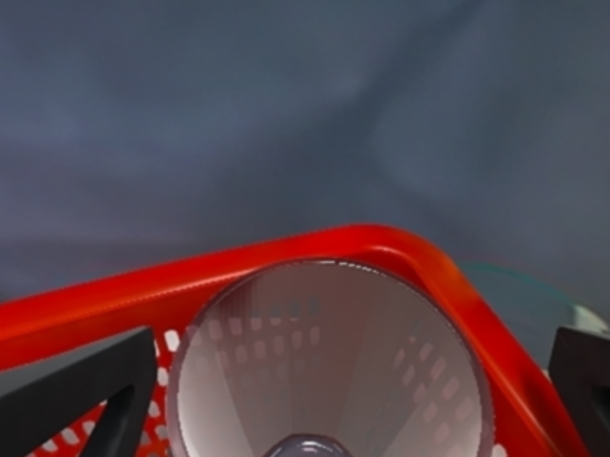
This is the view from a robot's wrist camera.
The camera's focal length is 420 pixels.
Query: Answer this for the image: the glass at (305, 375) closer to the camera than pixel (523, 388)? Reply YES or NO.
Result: NO.
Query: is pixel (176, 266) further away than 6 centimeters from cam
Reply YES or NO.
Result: YES.
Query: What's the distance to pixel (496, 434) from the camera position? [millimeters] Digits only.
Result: 120
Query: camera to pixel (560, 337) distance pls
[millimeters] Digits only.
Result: 102
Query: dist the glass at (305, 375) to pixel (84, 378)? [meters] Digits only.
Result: 0.107
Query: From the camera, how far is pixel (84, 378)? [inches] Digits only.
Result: 2.7
